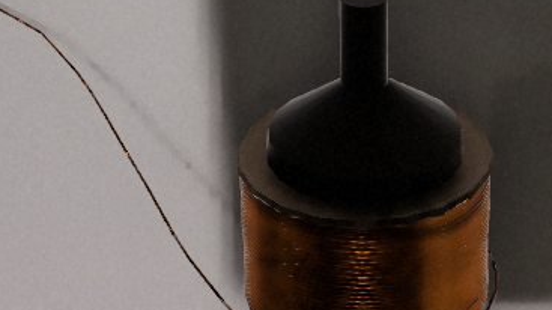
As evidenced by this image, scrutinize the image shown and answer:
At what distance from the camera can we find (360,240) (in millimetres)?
84

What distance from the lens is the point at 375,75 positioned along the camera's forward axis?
87 mm

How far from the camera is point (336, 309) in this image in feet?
0.289

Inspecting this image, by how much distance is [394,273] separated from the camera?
86 millimetres

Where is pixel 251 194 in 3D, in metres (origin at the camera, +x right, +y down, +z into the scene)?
(-0.002, 0.003, 0.089)

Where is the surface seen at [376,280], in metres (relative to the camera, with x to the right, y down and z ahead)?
(0.008, 0.010, 0.086)

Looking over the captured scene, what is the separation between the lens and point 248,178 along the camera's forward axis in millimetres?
89

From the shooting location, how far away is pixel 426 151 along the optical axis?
8.6 cm

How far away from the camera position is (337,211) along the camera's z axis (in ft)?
0.276

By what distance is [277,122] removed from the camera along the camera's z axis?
3.60 inches

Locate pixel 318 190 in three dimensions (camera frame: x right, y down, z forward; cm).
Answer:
(0.3, 0.3, 8.6)

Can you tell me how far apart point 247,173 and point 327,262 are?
0.010 meters

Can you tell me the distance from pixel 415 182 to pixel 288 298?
0.050ft

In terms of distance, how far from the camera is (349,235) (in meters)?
0.084

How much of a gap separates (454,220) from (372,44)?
1.6 centimetres
